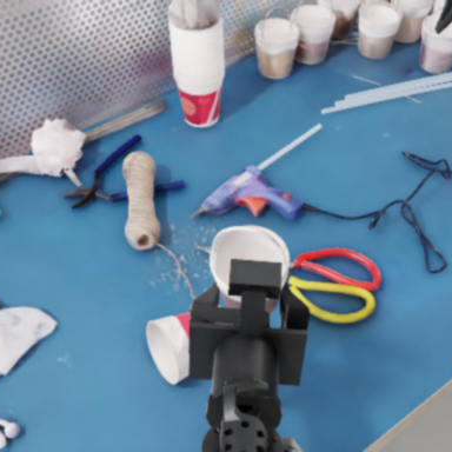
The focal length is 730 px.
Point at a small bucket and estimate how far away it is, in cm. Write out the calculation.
Location: (276, 44)
Endpoints: (255, 42), (297, 42)
Span in the image = 297 - 255 = 42 px
Physical span ≈ 6.8 cm
Depth = focal length · physical span / span in the image = 730 · 6.8 / 42 = 118.2 cm
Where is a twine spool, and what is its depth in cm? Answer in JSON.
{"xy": [150, 230], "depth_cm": 91.3}
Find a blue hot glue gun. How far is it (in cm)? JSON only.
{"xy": [254, 191], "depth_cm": 99.4}
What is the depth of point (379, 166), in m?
1.072
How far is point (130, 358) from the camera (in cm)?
82.8
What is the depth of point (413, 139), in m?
1.118
